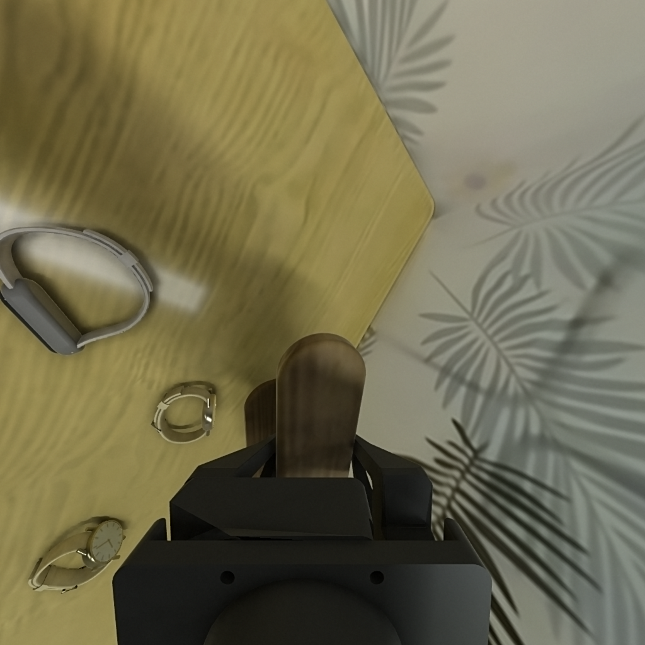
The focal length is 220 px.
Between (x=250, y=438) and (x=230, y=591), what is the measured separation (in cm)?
13.1

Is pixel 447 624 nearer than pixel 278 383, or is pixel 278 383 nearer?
pixel 447 624

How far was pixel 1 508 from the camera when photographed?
6.27 inches

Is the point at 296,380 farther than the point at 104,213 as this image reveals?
No

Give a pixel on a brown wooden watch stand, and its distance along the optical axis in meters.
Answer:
(325, 428), 0.129 meters

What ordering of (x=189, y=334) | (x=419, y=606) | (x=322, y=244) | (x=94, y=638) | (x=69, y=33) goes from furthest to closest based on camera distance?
(x=94, y=638), (x=322, y=244), (x=189, y=334), (x=69, y=33), (x=419, y=606)

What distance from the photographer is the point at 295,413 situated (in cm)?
11.9

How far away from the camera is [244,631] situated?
0.05m

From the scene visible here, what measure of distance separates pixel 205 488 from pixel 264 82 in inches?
9.60

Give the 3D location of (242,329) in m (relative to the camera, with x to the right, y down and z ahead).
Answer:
(-0.078, 0.006, 0.211)

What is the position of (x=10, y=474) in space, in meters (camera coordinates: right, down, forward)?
(-0.223, 0.109, 0.155)

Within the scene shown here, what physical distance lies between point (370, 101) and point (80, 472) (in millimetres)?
409

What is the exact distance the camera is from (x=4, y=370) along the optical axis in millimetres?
135

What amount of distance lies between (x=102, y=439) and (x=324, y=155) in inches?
12.09

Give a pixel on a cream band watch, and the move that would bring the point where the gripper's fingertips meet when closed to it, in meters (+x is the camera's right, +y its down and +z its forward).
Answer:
[109, 536], offset (-0.188, 0.107, 0.036)

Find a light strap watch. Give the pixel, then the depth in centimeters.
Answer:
(206,421), 19.0 centimeters

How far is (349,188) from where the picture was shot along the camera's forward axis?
219mm

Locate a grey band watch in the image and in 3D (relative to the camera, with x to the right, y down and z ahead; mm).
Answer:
(18,289), at (-162, -18, 115)

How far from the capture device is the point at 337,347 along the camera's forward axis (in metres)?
0.11

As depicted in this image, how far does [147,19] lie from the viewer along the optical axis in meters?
0.12

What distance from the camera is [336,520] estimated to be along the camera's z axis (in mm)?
69
